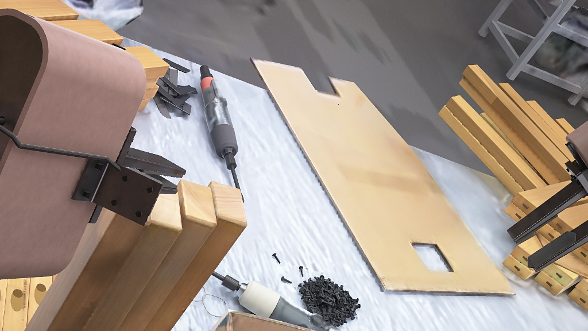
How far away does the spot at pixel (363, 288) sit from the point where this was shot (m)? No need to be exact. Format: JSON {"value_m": 1.6}
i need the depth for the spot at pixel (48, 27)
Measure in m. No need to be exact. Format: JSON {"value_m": 0.5}
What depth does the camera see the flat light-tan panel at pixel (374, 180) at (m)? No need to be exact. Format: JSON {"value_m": 1.9}
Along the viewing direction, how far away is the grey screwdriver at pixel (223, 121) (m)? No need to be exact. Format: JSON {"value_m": 1.7}
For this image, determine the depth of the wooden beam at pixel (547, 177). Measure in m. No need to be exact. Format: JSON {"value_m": 2.2}
